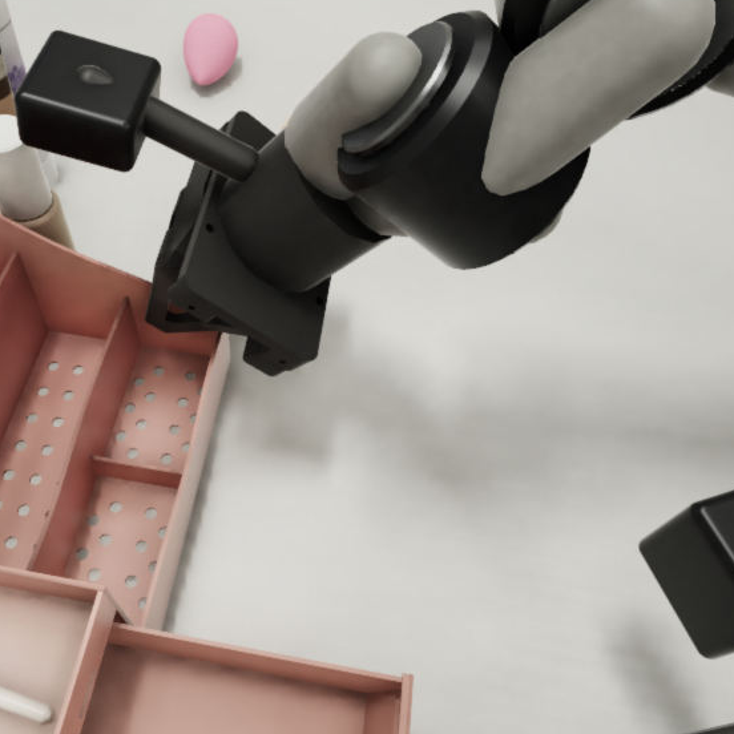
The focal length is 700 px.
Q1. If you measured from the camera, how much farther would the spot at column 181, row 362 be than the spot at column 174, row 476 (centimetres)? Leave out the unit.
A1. 5.2

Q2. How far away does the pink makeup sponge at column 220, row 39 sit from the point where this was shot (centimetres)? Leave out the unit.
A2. 48.2

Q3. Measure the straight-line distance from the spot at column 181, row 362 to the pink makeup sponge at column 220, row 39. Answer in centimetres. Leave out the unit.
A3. 25.2

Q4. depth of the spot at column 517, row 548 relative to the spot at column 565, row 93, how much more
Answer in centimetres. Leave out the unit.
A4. 17.0

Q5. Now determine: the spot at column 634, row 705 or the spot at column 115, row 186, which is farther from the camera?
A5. spot at column 115, row 186

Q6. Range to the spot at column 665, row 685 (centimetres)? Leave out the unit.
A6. 32.2

